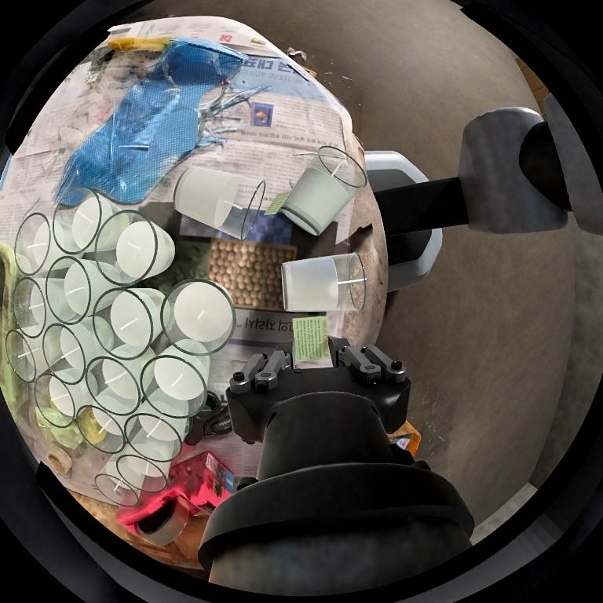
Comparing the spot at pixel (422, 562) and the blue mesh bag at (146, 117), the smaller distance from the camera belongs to the spot at pixel (422, 562).
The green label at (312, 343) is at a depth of 0.231 metres.
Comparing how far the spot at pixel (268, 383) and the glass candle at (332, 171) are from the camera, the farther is the glass candle at (332, 171).
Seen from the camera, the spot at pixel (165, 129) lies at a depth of 0.244 metres.
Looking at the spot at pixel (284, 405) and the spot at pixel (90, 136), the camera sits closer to the spot at pixel (284, 405).
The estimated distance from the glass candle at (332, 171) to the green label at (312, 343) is 0.172 metres.
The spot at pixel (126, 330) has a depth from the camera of 0.225 metres.
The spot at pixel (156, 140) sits 0.244 metres from the camera.
